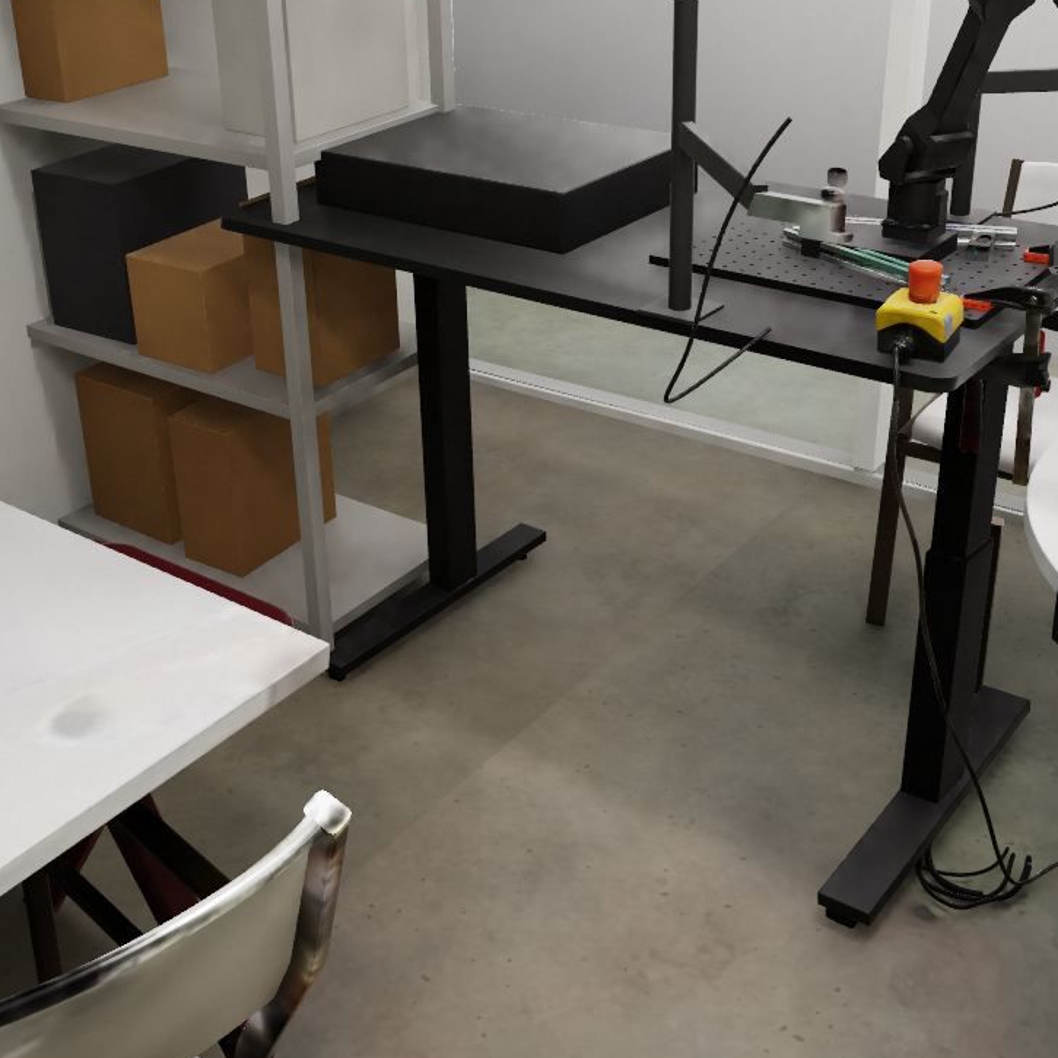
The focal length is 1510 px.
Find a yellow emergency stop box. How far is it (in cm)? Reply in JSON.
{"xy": [893, 318], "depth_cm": 170.2}
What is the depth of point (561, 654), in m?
2.68
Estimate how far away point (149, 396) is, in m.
2.81
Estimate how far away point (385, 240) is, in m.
2.21
